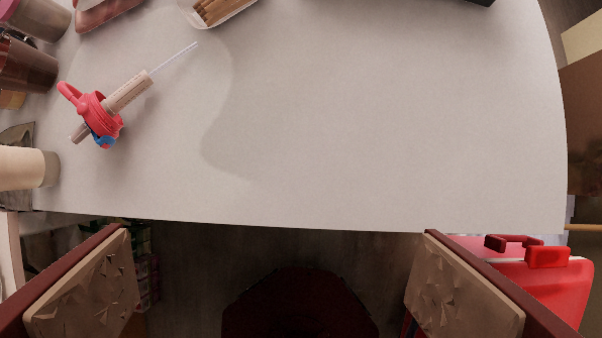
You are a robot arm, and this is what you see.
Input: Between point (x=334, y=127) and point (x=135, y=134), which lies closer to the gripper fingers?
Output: point (x=334, y=127)
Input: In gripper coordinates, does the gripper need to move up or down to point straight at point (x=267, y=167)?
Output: down
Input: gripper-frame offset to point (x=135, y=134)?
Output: left: 0.201 m / up: 0.028 m / forward: 0.358 m
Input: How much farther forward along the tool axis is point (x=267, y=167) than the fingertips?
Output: 0.306 m
